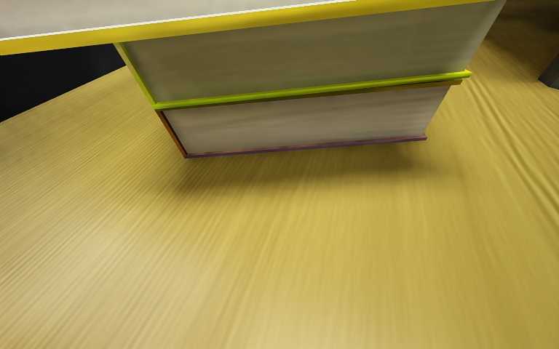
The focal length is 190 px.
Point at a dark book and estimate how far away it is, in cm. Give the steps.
Location: (222, 127)
Edges: (171, 136), (436, 109)
Size in pixels = √((436 − 171)² + (136 − 109)²) = 266 px
Actual size ≈ 16.7 cm
Depth = focal length × actual size / size in pixels = 190 × 16.7 / 266 = 11.9 cm
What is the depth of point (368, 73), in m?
0.099
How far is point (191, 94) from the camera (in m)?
0.102
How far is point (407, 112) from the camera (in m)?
0.116
